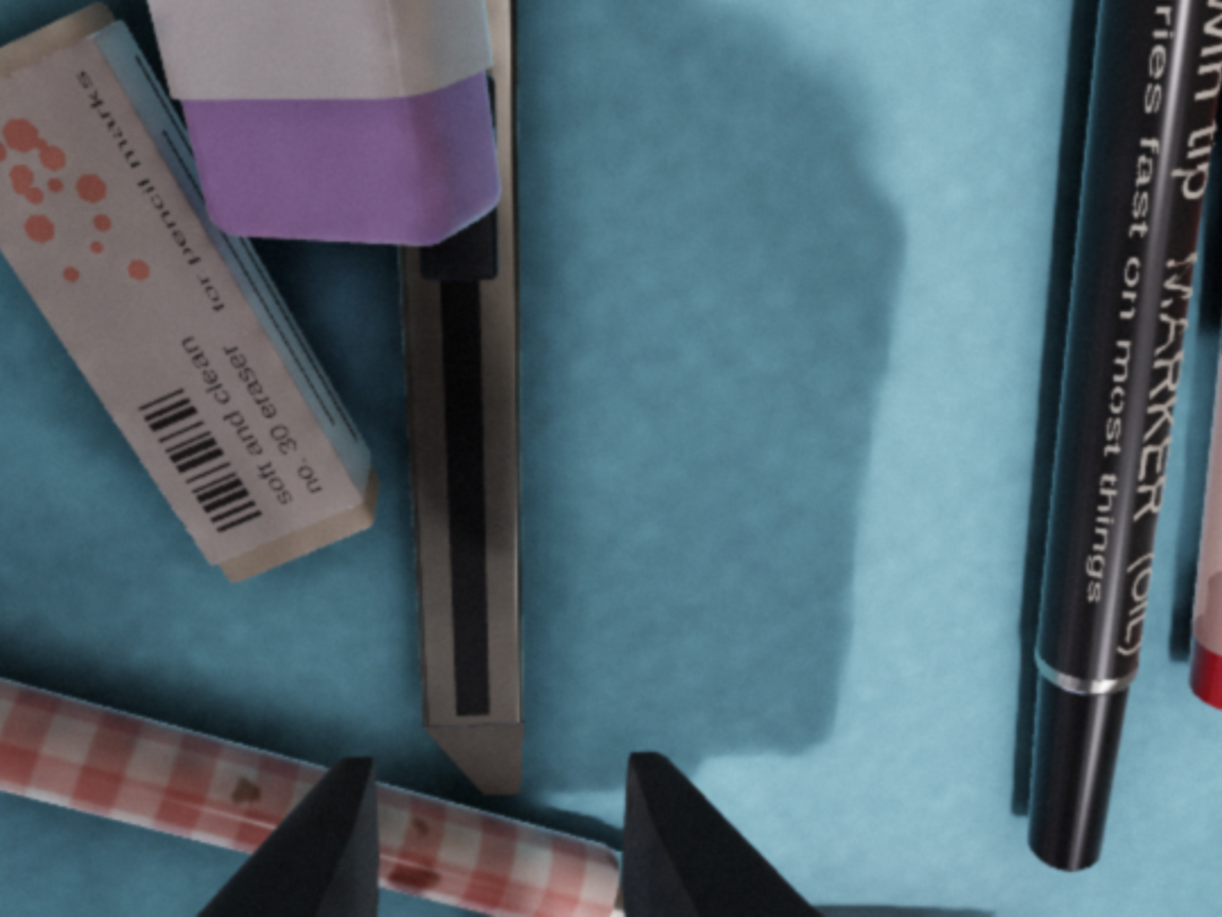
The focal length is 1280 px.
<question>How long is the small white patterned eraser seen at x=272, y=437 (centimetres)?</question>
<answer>about 5.0 centimetres</answer>
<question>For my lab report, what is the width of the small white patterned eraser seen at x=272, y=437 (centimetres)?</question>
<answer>about 1.8 centimetres</answer>
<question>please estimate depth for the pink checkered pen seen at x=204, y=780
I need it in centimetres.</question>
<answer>about 13.3 centimetres</answer>
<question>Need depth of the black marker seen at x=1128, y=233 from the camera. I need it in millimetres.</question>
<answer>about 115 millimetres</answer>
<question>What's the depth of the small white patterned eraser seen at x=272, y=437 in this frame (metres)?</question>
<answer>about 0.116 metres</answer>
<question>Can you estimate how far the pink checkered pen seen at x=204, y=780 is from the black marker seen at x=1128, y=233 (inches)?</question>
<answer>about 4.1 inches</answer>
